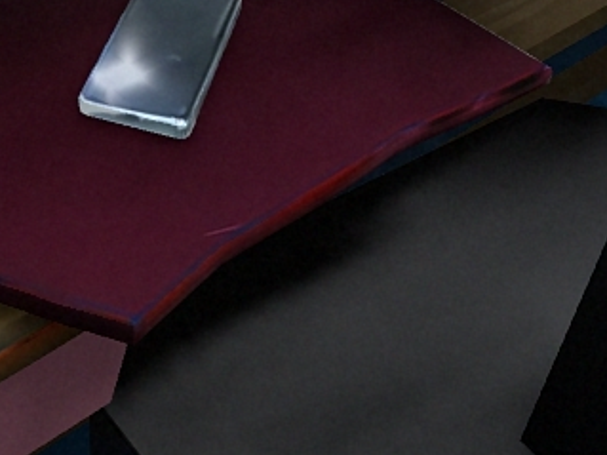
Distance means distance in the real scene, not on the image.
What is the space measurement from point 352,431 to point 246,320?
121 millimetres

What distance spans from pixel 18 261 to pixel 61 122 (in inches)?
4.81

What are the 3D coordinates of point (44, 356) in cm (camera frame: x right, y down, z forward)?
(-15.1, 7.5, 66.3)

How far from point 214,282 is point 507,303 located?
0.232m

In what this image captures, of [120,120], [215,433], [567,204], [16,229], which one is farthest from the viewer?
[567,204]

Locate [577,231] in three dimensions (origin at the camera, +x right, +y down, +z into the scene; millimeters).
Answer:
(232, 3, 986)

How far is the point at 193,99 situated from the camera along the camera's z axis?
735 millimetres

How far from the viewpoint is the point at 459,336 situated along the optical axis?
887mm

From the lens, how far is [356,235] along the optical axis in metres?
0.951

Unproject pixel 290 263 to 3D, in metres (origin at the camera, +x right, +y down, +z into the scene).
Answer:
(-0.011, 0.029, 0.919)

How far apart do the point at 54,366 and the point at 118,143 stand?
5.67 inches

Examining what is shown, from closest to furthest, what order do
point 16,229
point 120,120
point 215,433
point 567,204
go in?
point 16,229, point 120,120, point 215,433, point 567,204

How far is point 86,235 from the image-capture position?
2.154 ft

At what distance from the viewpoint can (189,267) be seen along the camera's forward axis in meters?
0.649

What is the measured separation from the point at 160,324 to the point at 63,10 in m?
0.241

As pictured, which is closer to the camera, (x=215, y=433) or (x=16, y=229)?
(x=16, y=229)

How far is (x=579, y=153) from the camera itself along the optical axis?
1.061 m

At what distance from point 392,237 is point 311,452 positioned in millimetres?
227

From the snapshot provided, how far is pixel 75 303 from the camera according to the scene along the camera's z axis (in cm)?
62.1

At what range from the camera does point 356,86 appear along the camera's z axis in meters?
0.784

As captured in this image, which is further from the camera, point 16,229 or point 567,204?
point 567,204

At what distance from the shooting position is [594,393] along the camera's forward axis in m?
0.743

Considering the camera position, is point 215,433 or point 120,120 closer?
point 120,120
